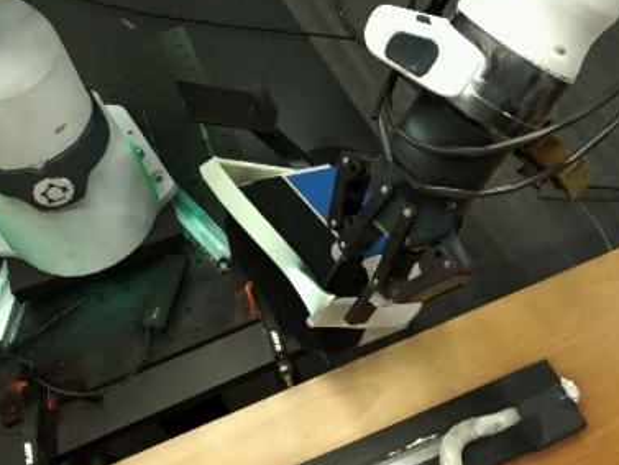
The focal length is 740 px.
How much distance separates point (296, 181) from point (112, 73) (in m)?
0.389

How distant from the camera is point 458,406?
25.01 inches

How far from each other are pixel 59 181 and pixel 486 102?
0.370 meters

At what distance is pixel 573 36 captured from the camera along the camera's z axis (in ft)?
1.404

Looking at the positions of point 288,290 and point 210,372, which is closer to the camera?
point 288,290

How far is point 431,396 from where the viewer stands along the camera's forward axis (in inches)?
26.11

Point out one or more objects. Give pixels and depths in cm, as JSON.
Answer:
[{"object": "power brick", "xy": [171, 291], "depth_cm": 72.6}]

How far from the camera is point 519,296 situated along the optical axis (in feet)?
2.334

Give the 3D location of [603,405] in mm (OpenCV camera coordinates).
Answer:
(259, 152, 637)

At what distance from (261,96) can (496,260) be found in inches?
38.38

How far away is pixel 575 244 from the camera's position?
1599 mm

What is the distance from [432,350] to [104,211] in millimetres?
329

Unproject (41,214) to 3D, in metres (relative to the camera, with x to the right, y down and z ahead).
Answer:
(-0.233, -0.016, 0.664)

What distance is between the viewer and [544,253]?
1594 mm

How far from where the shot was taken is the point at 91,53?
99.3cm

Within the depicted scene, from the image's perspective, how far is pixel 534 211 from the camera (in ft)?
5.460
